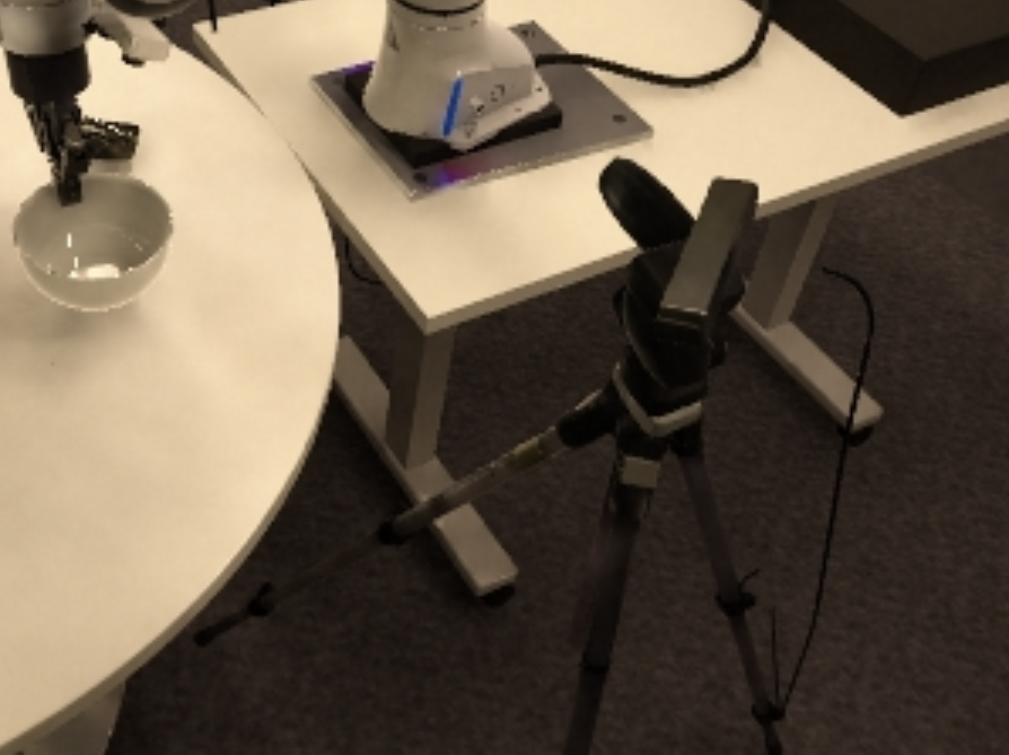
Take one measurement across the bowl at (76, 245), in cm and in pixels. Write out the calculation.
Physical span ≈ 15.3 cm
Edges: (13, 242), (172, 242)
Span in the image = 172 - 13 = 159 px
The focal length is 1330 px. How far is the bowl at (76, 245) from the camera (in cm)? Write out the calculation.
Depth = focal length × physical span / span in the image = 1330 × 15.3 / 159 = 128.0 cm
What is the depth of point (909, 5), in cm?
169.0
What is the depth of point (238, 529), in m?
1.137
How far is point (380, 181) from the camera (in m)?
1.504
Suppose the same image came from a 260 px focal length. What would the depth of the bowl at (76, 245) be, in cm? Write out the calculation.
Depth = focal length × physical span / span in the image = 260 × 15.3 / 159 = 25.0 cm
